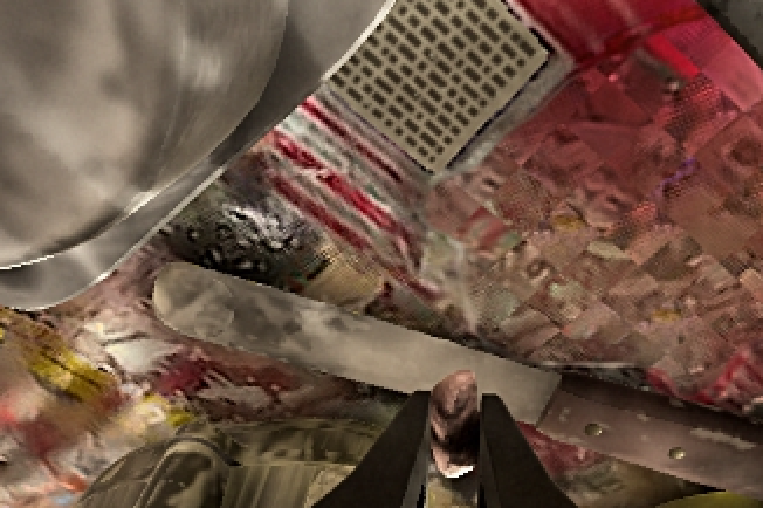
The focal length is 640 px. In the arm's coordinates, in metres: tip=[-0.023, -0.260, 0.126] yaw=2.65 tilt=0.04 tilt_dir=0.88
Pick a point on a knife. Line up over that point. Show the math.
Knife: at (186, 307)
Where the gripper would land: (464, 251)
Gap right in the image ≈ -0.074 m
Gap up in the image ≈ -0.015 m
Image right, in the arm's axes = (cos(yaw), sin(yaw)) = (cos(2.65), sin(2.65)) = (-0.882, 0.472)
Image up, in the arm's axes = (-sin(yaw), cos(yaw)) = (-0.472, -0.882)
Move = gap right × image right + gap up × image up = -0.074 × (-0.882, 0.472) + (-0.015) × (-0.472, -0.882) = (0.072, -0.022) m
Goal = tip + move = (-0.023, -0.260) + (0.072, -0.022) = (0.049, -0.282) m
Distance to move = √(0.072² + (-0.022)²) = 0.075 m
Lined up already (within 0.02 m)? 0.075 ≥ 0.02, so no
